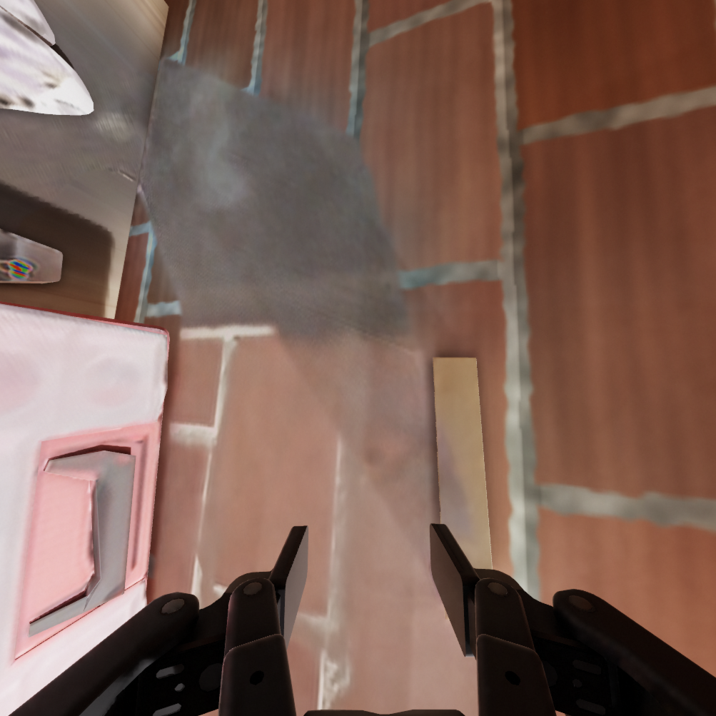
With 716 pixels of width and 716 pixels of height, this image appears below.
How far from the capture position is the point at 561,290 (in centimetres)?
21.3

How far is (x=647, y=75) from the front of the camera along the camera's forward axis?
0.216 meters

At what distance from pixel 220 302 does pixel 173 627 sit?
12.64 inches

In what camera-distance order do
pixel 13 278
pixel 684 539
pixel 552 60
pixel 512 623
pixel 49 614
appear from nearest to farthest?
pixel 512 623
pixel 684 539
pixel 49 614
pixel 552 60
pixel 13 278

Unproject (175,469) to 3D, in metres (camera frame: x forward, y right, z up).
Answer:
(0.309, -0.214, -0.130)

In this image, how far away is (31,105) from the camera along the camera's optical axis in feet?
0.952

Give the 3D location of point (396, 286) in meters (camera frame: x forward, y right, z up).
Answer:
(0.257, 0.037, 0.070)

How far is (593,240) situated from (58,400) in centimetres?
45.4

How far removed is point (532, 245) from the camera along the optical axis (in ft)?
0.736

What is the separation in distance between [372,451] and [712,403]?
0.238 m

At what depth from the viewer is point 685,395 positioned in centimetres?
18.0

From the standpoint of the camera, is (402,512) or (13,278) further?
(13,278)

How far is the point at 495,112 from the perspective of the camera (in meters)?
0.252

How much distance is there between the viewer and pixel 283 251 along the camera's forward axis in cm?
30.7

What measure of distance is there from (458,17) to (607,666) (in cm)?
48.6

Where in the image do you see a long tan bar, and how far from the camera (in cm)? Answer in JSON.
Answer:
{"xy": [460, 451], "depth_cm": 19.9}

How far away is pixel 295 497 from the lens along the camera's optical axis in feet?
0.846

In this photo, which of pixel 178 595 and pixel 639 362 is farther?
pixel 639 362
